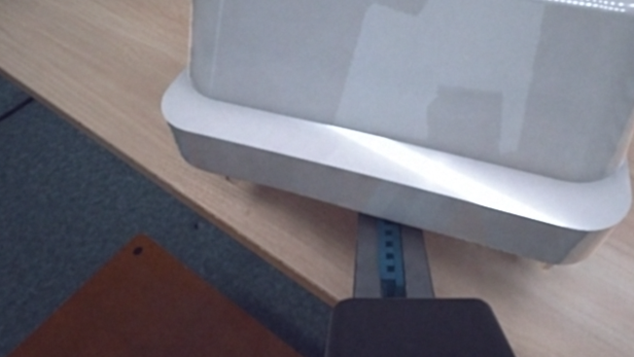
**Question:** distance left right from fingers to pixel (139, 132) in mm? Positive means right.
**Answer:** -129

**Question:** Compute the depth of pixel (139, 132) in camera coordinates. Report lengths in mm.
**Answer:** 226

